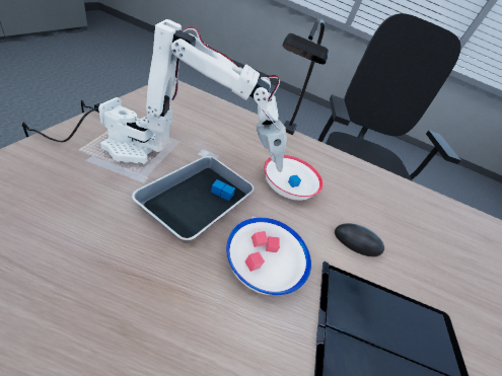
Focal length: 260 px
Figure out whether the black rectangular panel or the grey tray at x=141, y=198 is nearer the camera. The black rectangular panel, by the look of it.
Does the mouse measure less than 3 cm from side to side? No
Need to know how long the mouse is before moving on. Around 10.6 cm, longest side.
